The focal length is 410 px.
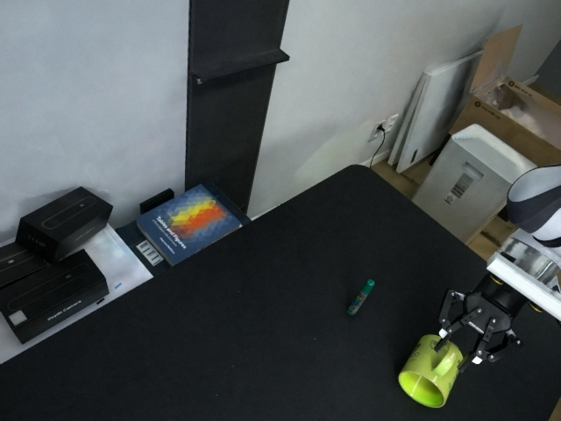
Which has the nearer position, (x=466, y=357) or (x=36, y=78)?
(x=466, y=357)

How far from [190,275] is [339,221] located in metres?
0.388

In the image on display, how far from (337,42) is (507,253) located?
98.1cm

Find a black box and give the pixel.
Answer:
(48, 294)

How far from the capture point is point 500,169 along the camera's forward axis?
1717 mm

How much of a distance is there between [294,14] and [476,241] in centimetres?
155.2

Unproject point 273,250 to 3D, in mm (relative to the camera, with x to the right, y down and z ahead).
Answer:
(-15, 89, 912)

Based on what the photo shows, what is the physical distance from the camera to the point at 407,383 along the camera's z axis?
0.761m

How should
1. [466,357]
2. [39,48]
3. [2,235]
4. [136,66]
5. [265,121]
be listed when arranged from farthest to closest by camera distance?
[265,121], [2,235], [136,66], [39,48], [466,357]

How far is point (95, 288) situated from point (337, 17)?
1.058 meters

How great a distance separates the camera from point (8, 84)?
79.3 centimetres

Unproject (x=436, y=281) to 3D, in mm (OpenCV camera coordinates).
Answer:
(363, 164, 945)

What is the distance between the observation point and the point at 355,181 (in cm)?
111.3

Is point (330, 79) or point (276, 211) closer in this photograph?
point (276, 211)

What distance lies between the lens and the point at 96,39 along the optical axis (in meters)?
0.845

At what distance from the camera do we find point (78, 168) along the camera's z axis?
103.9 cm

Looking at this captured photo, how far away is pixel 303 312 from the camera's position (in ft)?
2.711

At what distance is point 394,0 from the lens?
143.3cm
